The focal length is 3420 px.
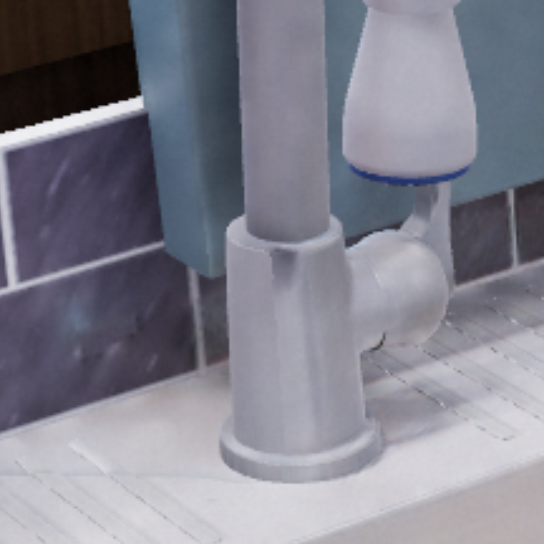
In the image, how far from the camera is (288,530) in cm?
101.5

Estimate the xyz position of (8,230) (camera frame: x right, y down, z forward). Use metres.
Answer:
(-0.081, -0.013, 1.056)

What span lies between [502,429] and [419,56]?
8.35 inches

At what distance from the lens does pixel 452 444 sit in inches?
41.74

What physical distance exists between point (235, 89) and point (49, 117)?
0.20 m

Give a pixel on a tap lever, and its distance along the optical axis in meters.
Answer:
(409, 321), 1.050 meters

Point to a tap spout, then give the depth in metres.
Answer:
[421, 71], 0.885 metres

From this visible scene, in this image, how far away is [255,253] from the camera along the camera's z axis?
1021mm

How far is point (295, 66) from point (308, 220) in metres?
0.05

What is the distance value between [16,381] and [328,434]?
0.339ft

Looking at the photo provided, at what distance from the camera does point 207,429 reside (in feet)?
3.54

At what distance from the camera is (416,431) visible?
1.07m

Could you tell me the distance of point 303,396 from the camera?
3.398 feet

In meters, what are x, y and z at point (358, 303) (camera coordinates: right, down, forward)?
(0.026, 0.010, 1.040)

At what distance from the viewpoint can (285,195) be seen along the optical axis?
3.336 feet

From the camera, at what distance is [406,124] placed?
2.910 ft
